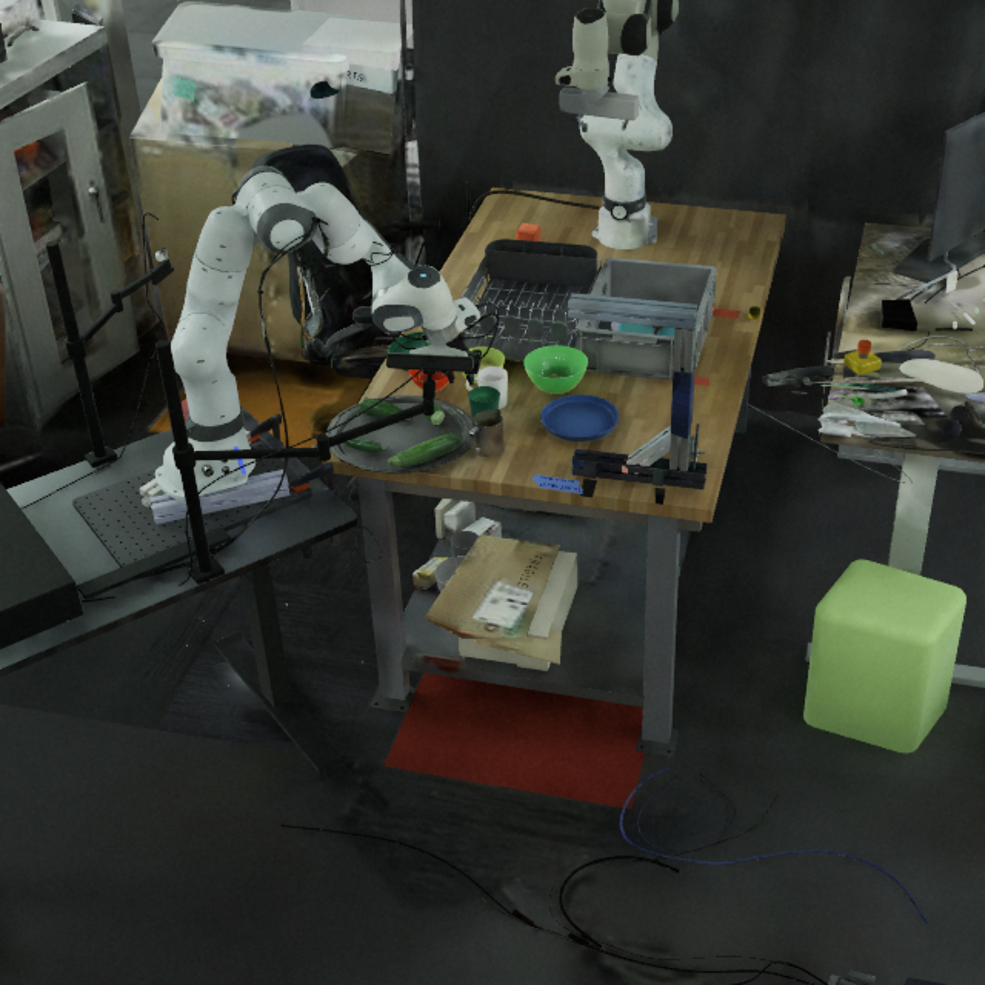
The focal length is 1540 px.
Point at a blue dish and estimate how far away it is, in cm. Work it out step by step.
Location: (580, 420)
Edge pixels: (540, 417), (618, 417)
Size in pixels = 618 - 540 = 78 px
Real size ≈ 18.5 cm
Depth = focal length × real size / size in pixels = 1540 × 18.5 / 78 = 365.3 cm
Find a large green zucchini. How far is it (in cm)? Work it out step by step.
Location: (414, 453)
Edge pixels: (389, 465), (460, 437)
Size in pixels = √((460 - 389)² + (465 - 437)²) = 76 px
Real size ≈ 18.5 cm
Depth = focal length × real size / size in pixels = 1540 × 18.5 / 76 = 374.9 cm
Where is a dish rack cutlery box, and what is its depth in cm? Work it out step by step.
Location: (508, 267)
Edge pixels: (486, 257), (597, 267)
Size in pixels = √((597 - 486)² + (267 - 257)²) = 111 px
Real size ≈ 29.9 cm
Depth = focal length × real size / size in pixels = 1540 × 29.9 / 111 = 414.8 cm
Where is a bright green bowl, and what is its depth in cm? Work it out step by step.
Location: (564, 362)
Edge pixels: (526, 369), (586, 369)
Size in pixels = 586 - 526 = 60 px
Real size ≈ 14.8 cm
Depth = focal length × real size / size in pixels = 1540 × 14.8 / 60 = 379.9 cm
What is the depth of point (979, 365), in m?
3.808
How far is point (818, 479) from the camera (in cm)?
473.6
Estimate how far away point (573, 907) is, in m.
3.444
